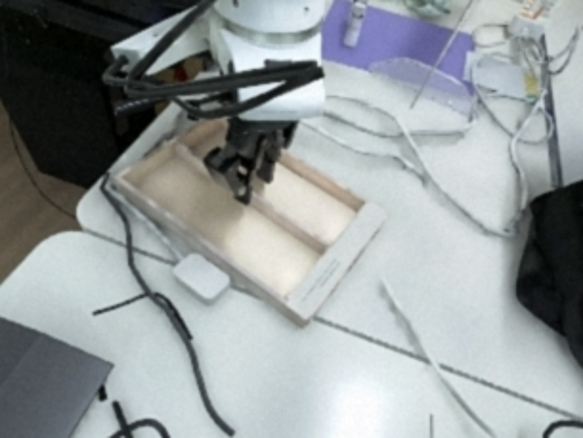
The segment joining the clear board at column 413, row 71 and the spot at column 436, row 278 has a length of 15 in.
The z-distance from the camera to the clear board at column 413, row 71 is 26 in.
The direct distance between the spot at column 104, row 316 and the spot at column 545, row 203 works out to 22 in.
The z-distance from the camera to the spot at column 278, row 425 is 14 in.
